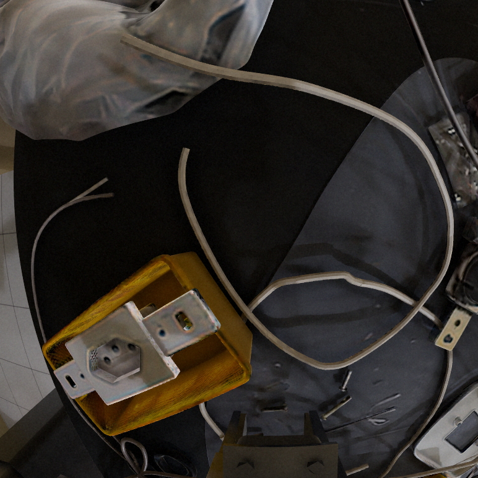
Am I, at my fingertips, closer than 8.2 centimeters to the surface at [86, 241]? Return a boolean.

false

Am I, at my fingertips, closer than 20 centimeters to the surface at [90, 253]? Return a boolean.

true

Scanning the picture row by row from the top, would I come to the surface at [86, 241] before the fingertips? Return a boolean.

true

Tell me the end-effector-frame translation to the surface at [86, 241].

left: 11.7 centimeters, up: 10.3 centimeters, forward: 0.9 centimeters

